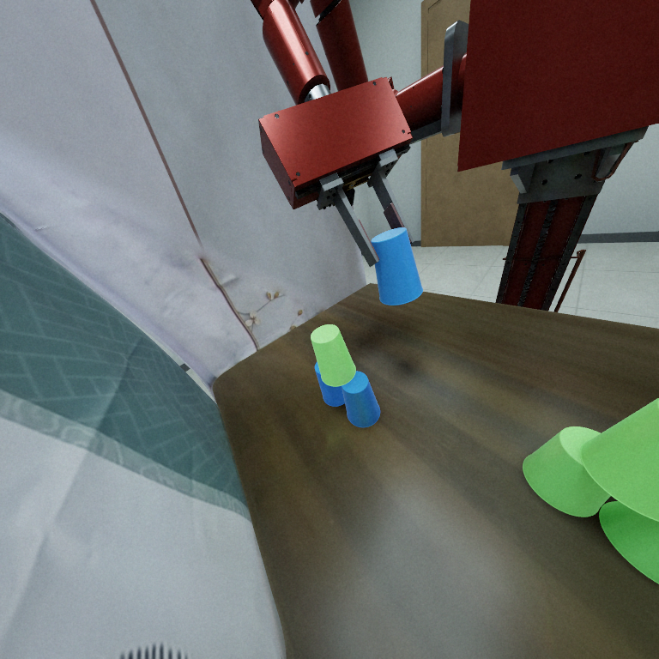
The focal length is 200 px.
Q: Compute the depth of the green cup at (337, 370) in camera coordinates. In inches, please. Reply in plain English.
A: Maybe 11.6 inches.
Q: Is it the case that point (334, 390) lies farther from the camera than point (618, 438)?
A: yes
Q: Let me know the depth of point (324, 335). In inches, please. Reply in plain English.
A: Around 11.1 inches.
